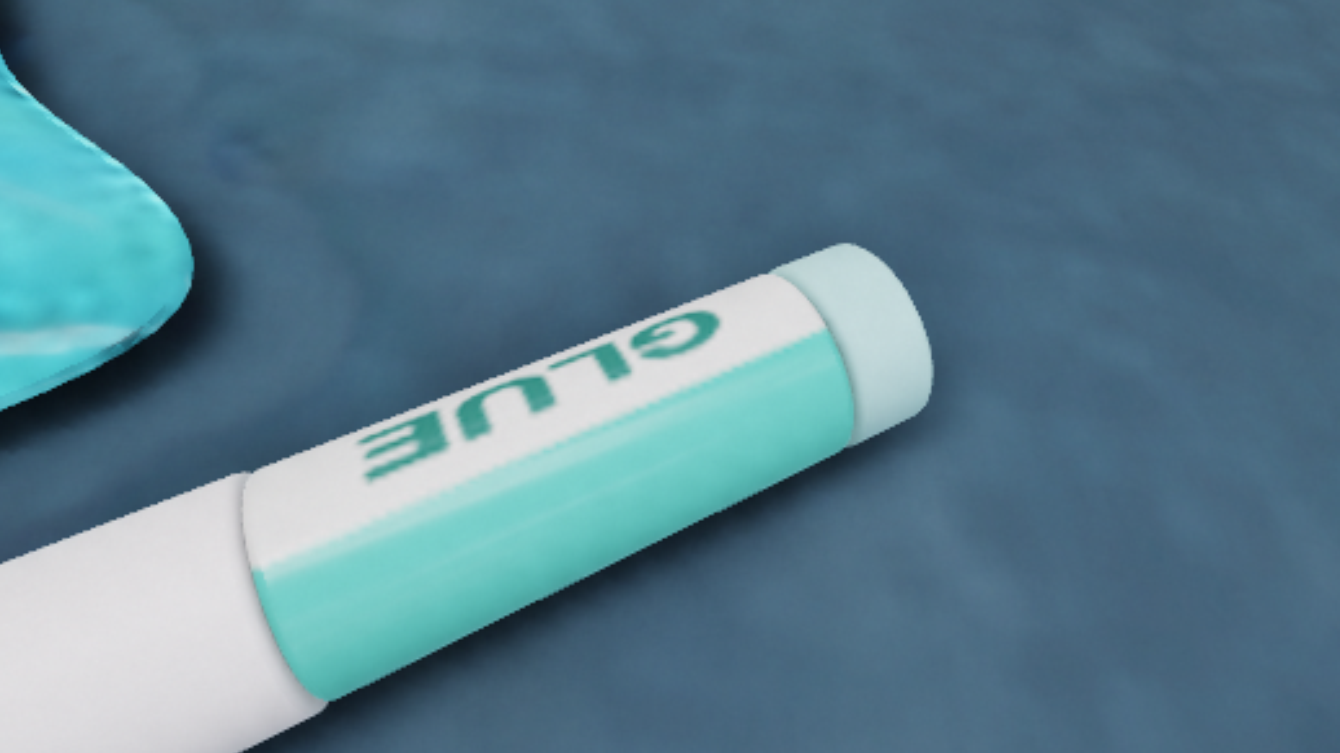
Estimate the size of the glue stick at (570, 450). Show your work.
Real span ≈ 6.9 cm
Edges: (261, 602), (903, 287)
Apparent span = √((903 - 261)² + (602 - 287)²) = 715 px
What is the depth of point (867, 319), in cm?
8.8
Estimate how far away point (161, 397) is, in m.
0.100
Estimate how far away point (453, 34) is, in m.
0.145
